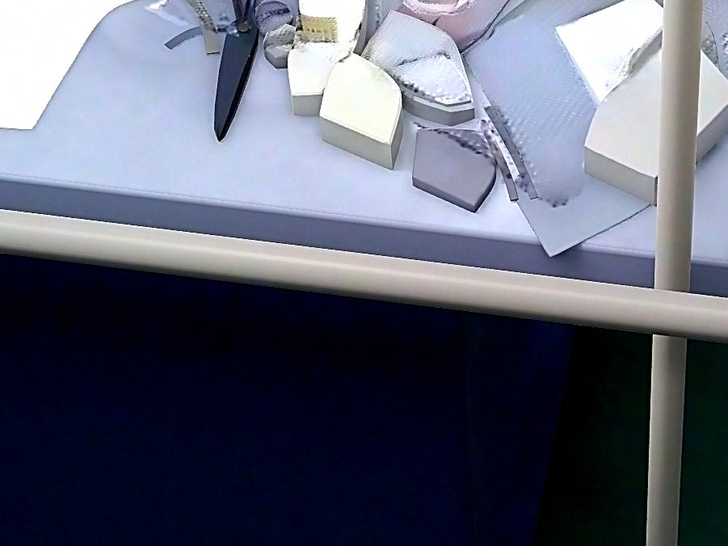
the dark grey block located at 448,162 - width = 0.2 feet
